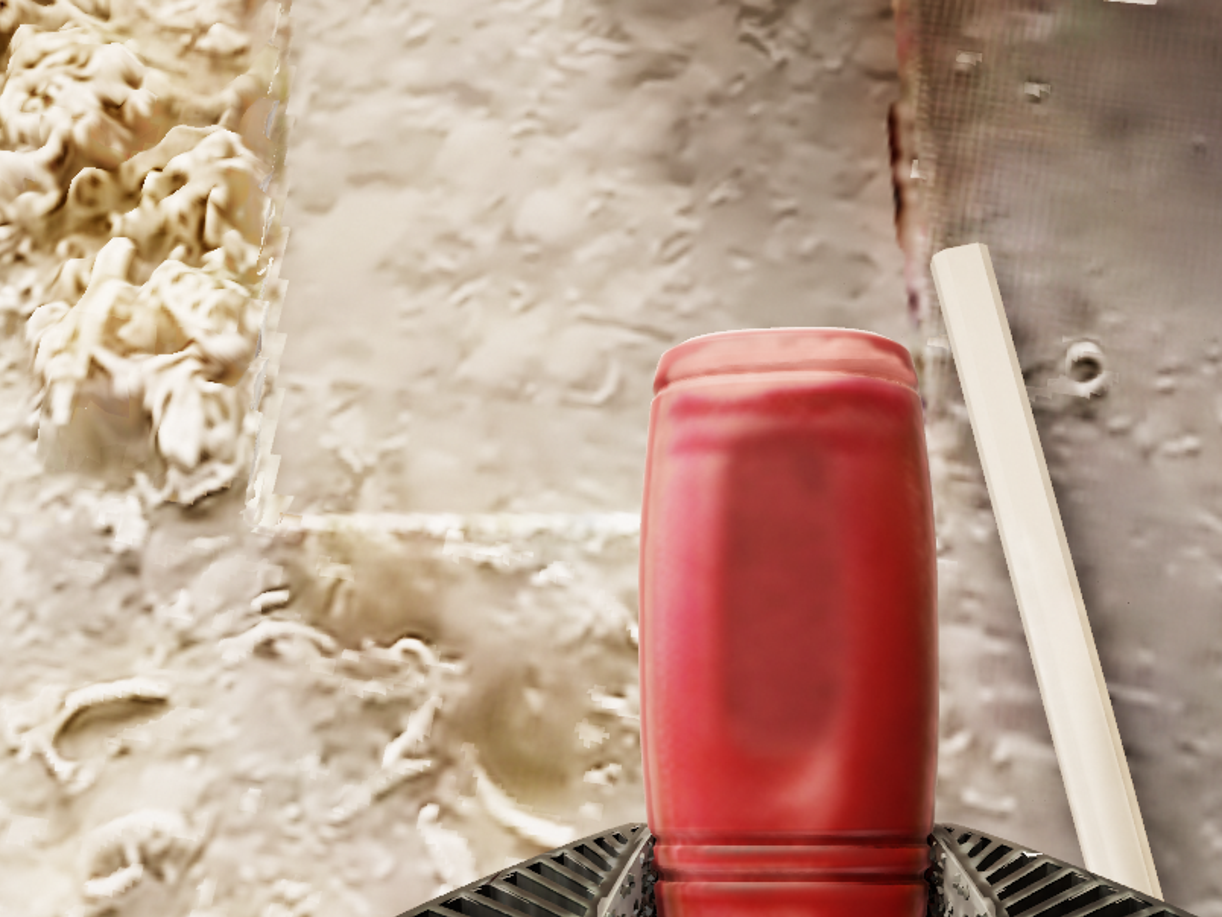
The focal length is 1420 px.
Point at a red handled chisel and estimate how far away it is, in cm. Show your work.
Position in the image: (824, 514)
Endpoints: (638, 650), (938, 650)
Apparent span = 938 - 638 = 300 px
Physical span ≈ 3.6 cm
Distance = focal length · physical span / apparent span = 1420 · 3.6 / 300 = 17.0 cm
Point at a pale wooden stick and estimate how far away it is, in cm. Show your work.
Position in the image: (962, 304)
Endpoints: (1013, 586), (1074, 570)
Apparent span = √((1074 - 1013)² + (586 - 570)²) = 63 px
Physical span ≈ 1.1 cm
Distance = focal length · physical span / apparent span = 1420 · 1.1 / 63 = 24.8 cm
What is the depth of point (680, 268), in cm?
27.0
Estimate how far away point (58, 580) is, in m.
0.254
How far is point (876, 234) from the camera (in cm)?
27.1
